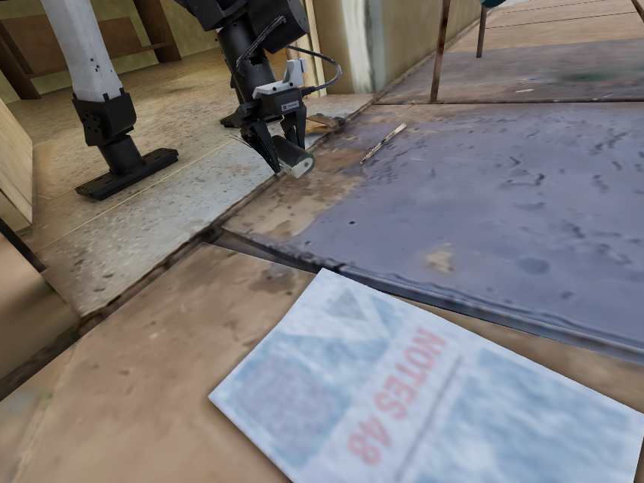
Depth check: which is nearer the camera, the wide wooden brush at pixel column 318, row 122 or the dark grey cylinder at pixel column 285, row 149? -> the dark grey cylinder
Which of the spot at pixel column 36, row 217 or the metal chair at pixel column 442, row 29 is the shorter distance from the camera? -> the spot at pixel column 36, row 217
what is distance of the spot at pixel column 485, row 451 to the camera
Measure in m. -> 0.196 m
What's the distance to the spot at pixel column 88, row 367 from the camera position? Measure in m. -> 0.307 m
